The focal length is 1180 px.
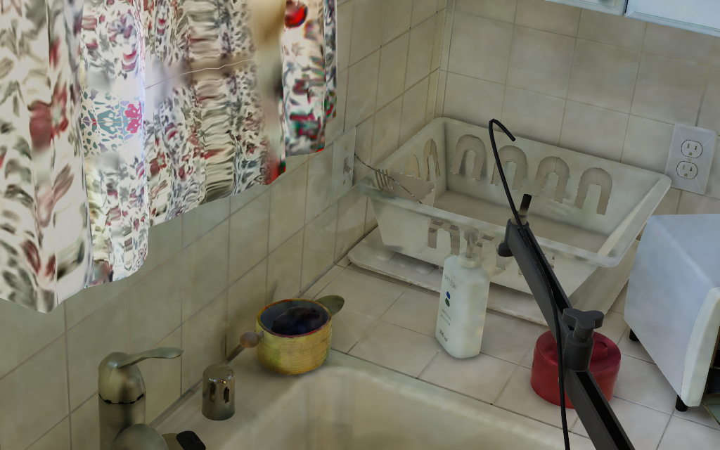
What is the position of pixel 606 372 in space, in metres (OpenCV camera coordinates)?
(0.333, 0.199, 1.595)

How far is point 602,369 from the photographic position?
63.17 inches

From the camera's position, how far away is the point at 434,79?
2.11 m

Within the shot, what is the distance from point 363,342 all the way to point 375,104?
0.40 metres

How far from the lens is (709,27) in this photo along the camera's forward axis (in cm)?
156.8

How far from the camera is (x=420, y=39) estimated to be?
199.4cm

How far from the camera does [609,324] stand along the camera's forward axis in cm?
181.8

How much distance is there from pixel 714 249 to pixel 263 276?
2.074 feet

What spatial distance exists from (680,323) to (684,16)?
0.41m

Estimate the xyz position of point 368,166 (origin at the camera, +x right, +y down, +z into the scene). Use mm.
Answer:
(14, -93, 1862)

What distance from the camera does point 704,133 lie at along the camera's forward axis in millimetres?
1943

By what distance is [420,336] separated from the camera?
1748 millimetres

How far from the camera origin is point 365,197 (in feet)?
6.44

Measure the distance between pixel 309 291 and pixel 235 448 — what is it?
1.302ft

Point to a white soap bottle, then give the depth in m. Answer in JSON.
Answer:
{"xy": [458, 330], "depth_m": 1.682}

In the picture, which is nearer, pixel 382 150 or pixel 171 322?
pixel 171 322

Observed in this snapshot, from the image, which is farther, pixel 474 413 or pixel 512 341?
pixel 512 341
